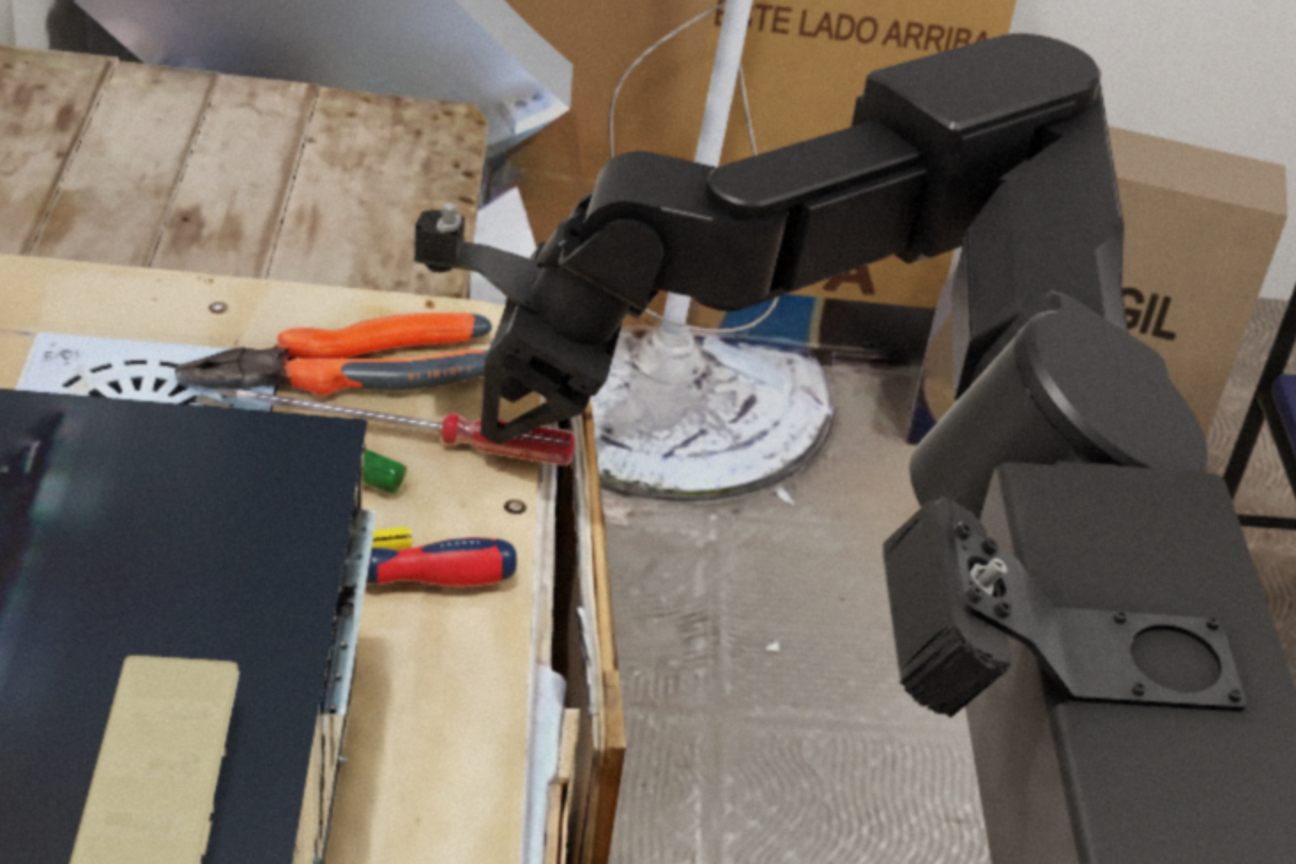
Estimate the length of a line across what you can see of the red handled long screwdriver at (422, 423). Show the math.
Real size ≈ 23.0 cm
Opposite edges: (213, 389), (574, 449)
Size in the image = sqrt((574 - 213)^2 + (449 - 389)^2) = 366 px
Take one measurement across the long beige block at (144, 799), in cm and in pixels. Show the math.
Real size ≈ 4.8 cm
Opposite edges: (90, 787), (210, 814)
Size in the image = sqrt((210 - 90)^2 + (814 - 787)^2) = 123 px
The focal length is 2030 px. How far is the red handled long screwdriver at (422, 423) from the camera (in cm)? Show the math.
Distance = focal length * real size / size in the image = 2030 * 23.0 / 366 = 127.6 cm
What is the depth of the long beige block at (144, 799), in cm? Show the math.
Distance = focal length * real size / size in the image = 2030 * 4.8 / 123 = 79.2 cm
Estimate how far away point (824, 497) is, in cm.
282.9
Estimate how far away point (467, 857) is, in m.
1.051
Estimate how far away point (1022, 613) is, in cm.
82.9
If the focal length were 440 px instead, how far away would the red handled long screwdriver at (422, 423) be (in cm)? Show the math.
Distance = focal length * real size / size in the image = 440 * 23.0 / 366 = 27.7 cm
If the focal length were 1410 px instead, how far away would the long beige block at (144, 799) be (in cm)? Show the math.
Distance = focal length * real size / size in the image = 1410 * 4.8 / 123 = 55.0 cm
